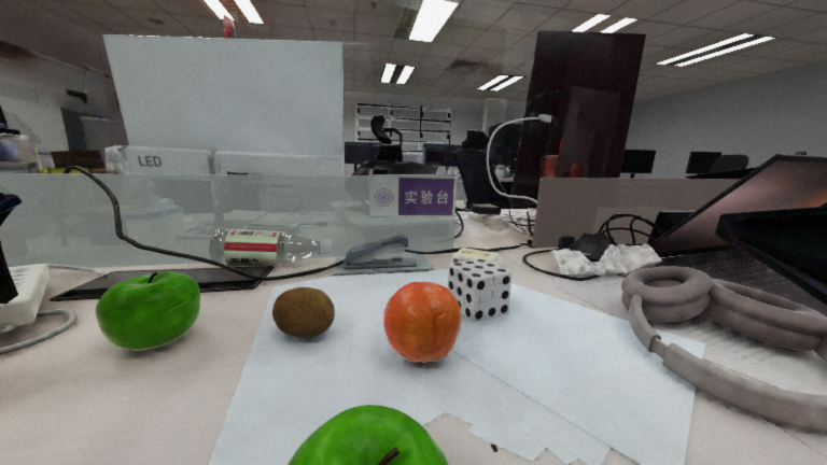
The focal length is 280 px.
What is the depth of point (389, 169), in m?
0.77
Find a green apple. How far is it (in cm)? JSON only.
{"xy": [163, 311], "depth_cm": 27.4}
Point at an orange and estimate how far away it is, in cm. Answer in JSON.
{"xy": [424, 336], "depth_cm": 24.3}
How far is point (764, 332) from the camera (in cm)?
29.9
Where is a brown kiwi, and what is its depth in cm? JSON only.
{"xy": [296, 315], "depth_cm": 29.1}
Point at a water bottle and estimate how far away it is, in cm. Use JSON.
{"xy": [257, 254], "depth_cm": 49.3}
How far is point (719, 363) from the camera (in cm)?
28.3
